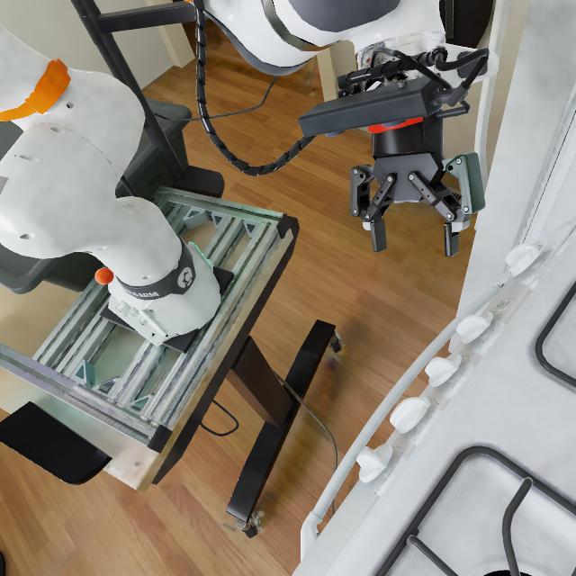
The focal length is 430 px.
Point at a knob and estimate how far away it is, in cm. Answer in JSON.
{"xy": [469, 328], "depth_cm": 54.2}
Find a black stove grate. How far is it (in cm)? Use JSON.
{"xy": [571, 293], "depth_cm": 47.9}
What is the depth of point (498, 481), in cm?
42.1
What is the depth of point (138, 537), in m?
1.326
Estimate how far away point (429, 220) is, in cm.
173.6
